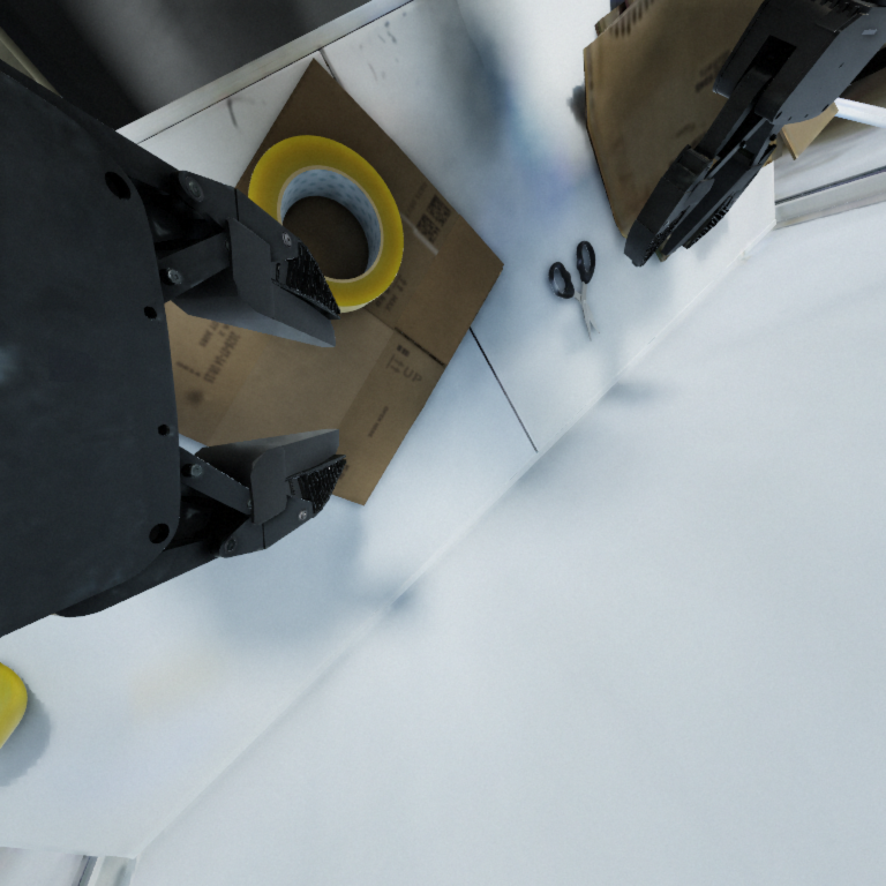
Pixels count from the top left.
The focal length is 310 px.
Quick one: in the hand's frame, is the black handled scissors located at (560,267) up or down from the tool line, and how far? [centimetres] Just the number. Use signs: + is down. -16.4
Determine if the yellow tape roll located at (309,169) is positioned left of the end effector. yes
Right or left: which way to slide the gripper toward the black handled scissors? right
To line the hand up with the surface at (565,298), how far left or right, and how far up or down? [centimetres] Just the number. Use signs: + is right and down. [+19.4, -13.0]
